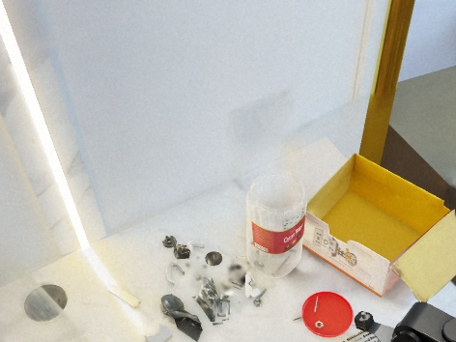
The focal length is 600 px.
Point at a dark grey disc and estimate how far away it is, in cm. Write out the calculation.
Position in the image: (46, 302)
Opposite edges: (30, 318), (60, 287)
Apparent span = √((60 - 30)² + (318 - 287)²) = 43 px
Actual span ≈ 8.7 cm
Distance from the camera = focal length × actual span / apparent span = 600 × 8.7 / 43 = 121.4 cm
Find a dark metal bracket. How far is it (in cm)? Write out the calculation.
Position in the image: (190, 328)
Opposite edges: (161, 297), (200, 335)
Apparent span = √((200 - 161)² + (335 - 297)²) = 54 px
Actual span ≈ 11.5 cm
Distance from the camera = focal length × actual span / apparent span = 600 × 11.5 / 54 = 127.8 cm
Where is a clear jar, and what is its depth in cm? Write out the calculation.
Position in the image: (265, 242)
Opposite edges: (246, 223), (305, 223)
Apparent span = 305 - 246 = 59 px
Actual span ≈ 11.7 cm
Distance from the camera = focal length × actual span / apparent span = 600 × 11.7 / 59 = 119.0 cm
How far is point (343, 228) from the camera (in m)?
1.37
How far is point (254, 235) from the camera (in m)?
1.19
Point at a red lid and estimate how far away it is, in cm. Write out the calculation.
Position in the image: (332, 314)
Opposite edges: (302, 314), (353, 314)
Apparent span = 353 - 302 = 51 px
Actual span ≈ 10.5 cm
Distance from the camera = focal length × actual span / apparent span = 600 × 10.5 / 51 = 123.5 cm
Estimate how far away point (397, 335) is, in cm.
96.0
